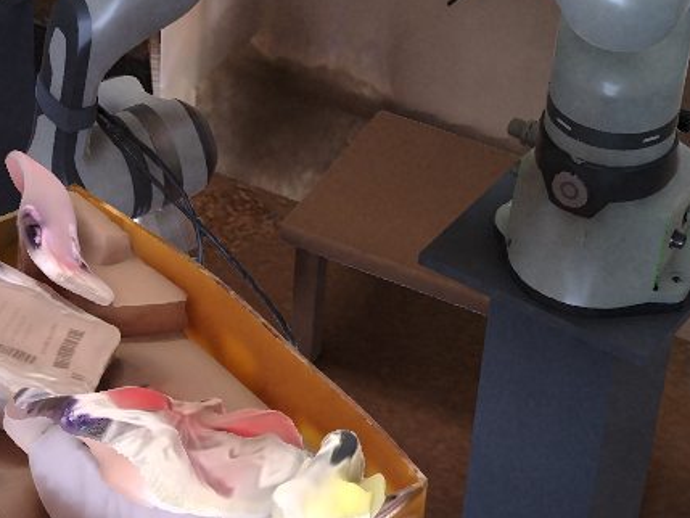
The camera sees pixel (488, 110) at a depth of 2.56 m.
Measured from the camera, the farther of pixel (319, 21) and pixel (256, 427) is pixel (319, 21).
The distance from the camera to pixel (320, 76) comes out to 2.64 m.
Of the pair pixel (373, 148) and the pink curved strip at pixel (60, 246), the one farther out is pixel (373, 148).
